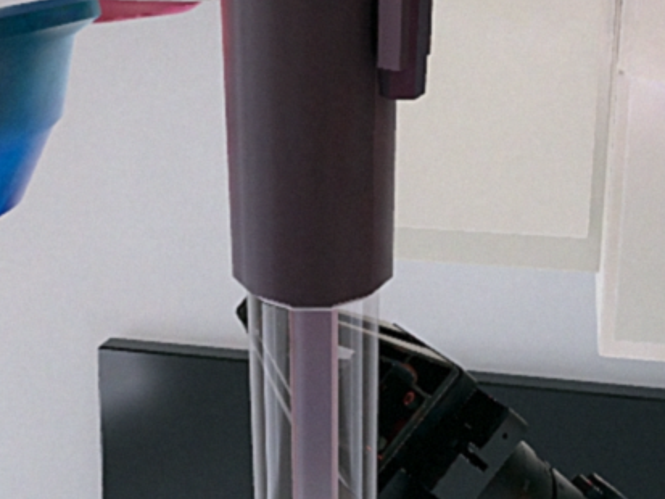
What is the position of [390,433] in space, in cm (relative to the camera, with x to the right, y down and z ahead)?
(2.2, 7.2, 45.2)

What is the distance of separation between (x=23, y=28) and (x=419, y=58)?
669mm

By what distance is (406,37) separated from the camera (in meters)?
0.065

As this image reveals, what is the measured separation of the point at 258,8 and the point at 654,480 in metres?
1.990

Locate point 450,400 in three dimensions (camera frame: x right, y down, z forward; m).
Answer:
(0.046, 0.059, 0.454)

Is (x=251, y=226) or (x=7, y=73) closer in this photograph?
(x=251, y=226)

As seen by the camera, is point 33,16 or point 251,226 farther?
point 33,16

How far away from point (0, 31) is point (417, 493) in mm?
393

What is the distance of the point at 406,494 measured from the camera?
0.449m

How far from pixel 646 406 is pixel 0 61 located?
4.762ft

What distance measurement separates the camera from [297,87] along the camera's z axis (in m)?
0.066

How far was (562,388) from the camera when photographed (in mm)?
1945

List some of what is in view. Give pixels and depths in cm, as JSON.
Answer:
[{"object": "clear black pen", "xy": [338, 60], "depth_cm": 6.5}]

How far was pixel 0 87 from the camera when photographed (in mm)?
718

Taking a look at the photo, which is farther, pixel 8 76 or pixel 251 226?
pixel 8 76

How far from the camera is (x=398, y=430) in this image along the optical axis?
0.449 m

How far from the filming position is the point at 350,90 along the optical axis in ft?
0.218

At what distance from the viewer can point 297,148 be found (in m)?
0.067
